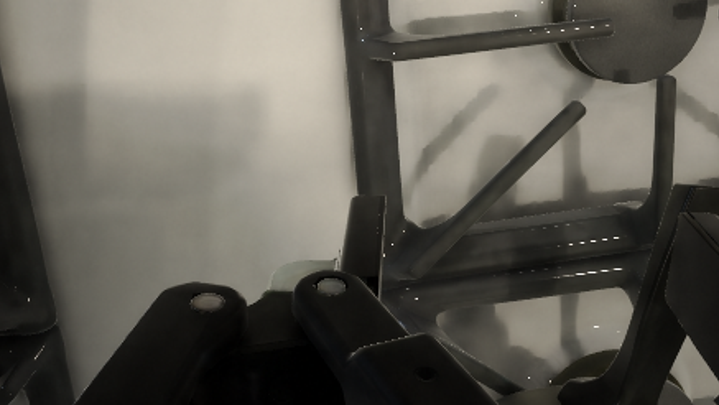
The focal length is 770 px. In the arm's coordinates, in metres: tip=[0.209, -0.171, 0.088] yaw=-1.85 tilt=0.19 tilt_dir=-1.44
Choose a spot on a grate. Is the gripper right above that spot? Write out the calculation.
Grate: pixel (45, 387)
Where the gripper would land: (391, 84)
Error right in the picture ≈ -0.151 m
Error up in the picture ≈ -0.140 m
Picture right, in the arm's axes = (cos(yaw), sin(yaw)) = (cos(-1.85), sin(-1.85)) = (-0.276, -0.961)
Picture up, in the arm's axes = (-sin(yaw), cos(yaw)) = (0.961, -0.276)
Move = error right × picture right + error up × picture up = -0.151 × (-0.276, -0.961) + (-0.140) × (0.961, -0.276) = (-0.093, 0.184) m
Goal = tip + move = (0.209, -0.171) + (-0.093, 0.184) = (0.116, 0.013) m
Distance to move = √((-0.093)² + 0.184²) = 0.206 m
Lined up (within 0.02 m)? 0.206 ≥ 0.02, so no
